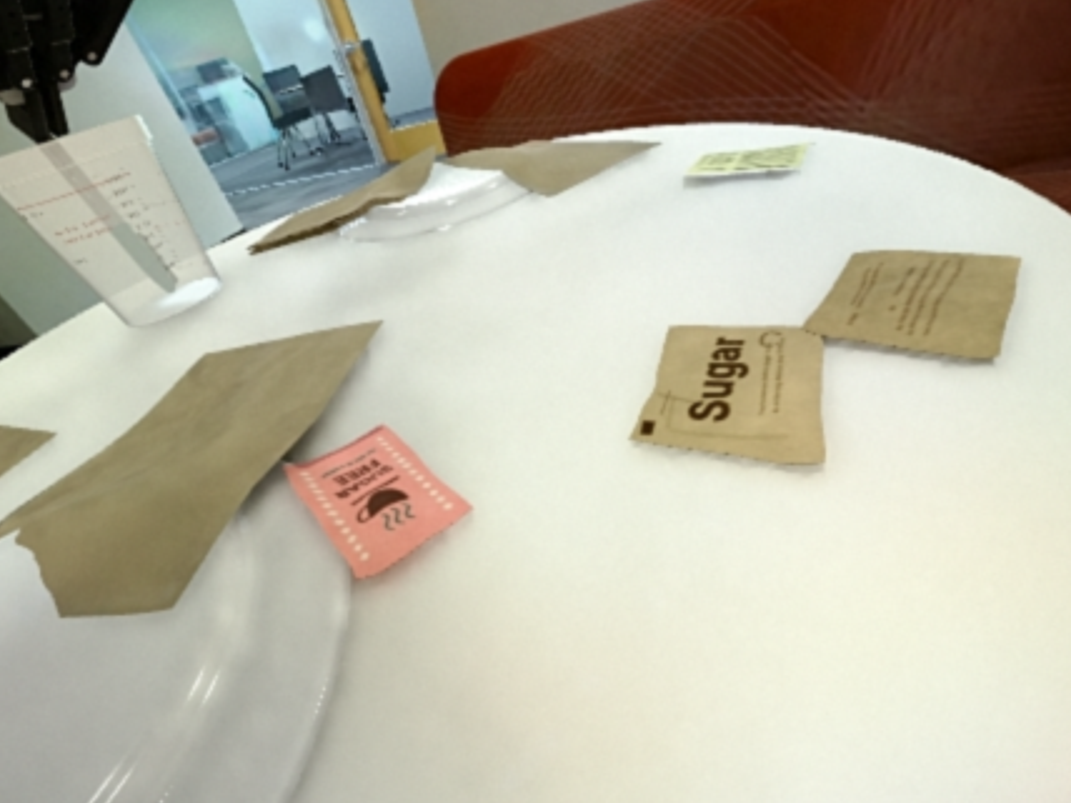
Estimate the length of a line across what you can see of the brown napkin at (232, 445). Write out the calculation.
Physical span ≈ 15.4 cm
Opposite edges: (50, 593), (382, 324)
Apparent span = √((382 - 50)² + (593 - 324)²) = 427 px
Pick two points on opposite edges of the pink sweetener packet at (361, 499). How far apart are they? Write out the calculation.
Physical span ≈ 3.5 cm
Opposite edges: (323, 526), (420, 459)
Apparent span = √((420 - 323)² + (526 - 459)²) = 118 px
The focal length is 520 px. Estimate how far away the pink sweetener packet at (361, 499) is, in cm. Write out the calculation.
Distance from the camera = focal length · physical span / apparent span = 520 · 3.5 / 118 = 15.4 cm
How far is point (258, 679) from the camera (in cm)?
11.4
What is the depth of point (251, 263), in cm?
40.7
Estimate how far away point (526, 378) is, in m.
0.19
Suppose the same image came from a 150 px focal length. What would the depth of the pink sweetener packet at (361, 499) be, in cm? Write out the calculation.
Distance from the camera = focal length · physical span / apparent span = 150 · 3.5 / 118 = 4.4 cm
